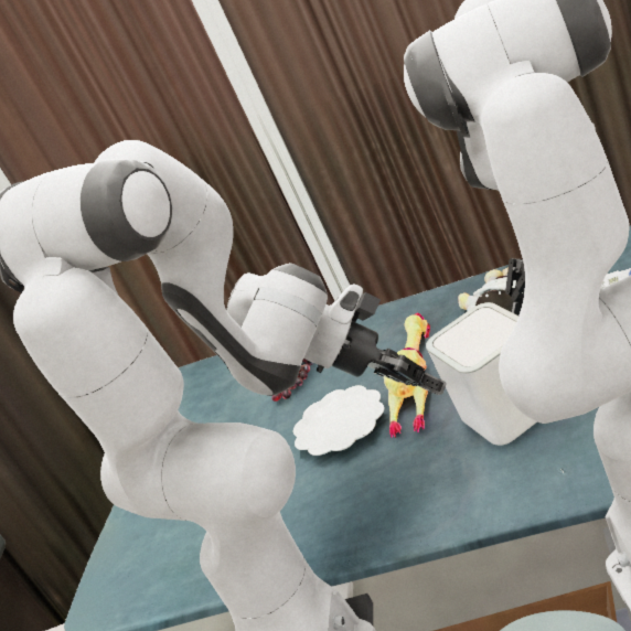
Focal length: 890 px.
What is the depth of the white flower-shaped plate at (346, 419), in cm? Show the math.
Physical size ≈ 17.5 cm
Opposite edges: (296, 448), (379, 393)
Apparent size = √((379 - 296)² + (448 - 393)²) = 100 px
Distance from the camera = focal length × physical size / apparent size = 890 × 17.5 / 100 = 155.8 cm
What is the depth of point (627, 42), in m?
1.735
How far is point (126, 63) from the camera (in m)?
1.771
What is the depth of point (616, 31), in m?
1.724
